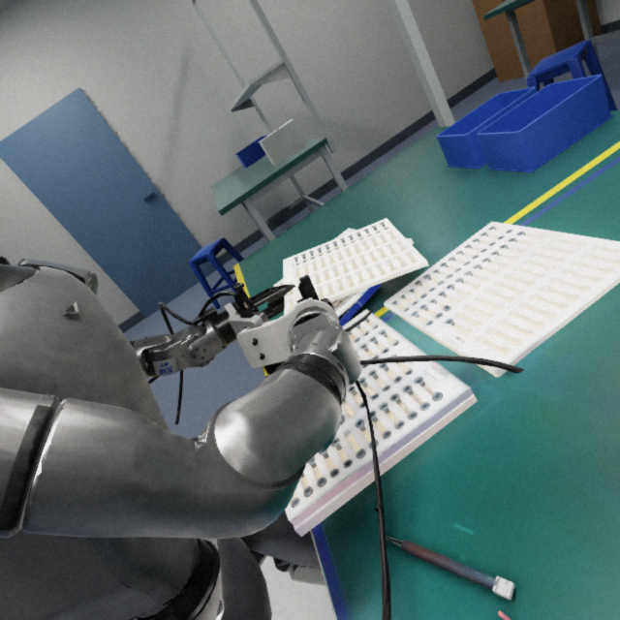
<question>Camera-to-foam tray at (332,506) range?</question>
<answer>394 mm</answer>
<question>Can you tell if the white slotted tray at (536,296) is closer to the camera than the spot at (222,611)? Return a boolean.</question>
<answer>false</answer>
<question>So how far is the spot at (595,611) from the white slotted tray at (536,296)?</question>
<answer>311 mm</answer>
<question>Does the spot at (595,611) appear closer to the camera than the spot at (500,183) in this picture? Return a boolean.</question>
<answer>true</answer>
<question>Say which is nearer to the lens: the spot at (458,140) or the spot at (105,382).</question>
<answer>the spot at (105,382)</answer>
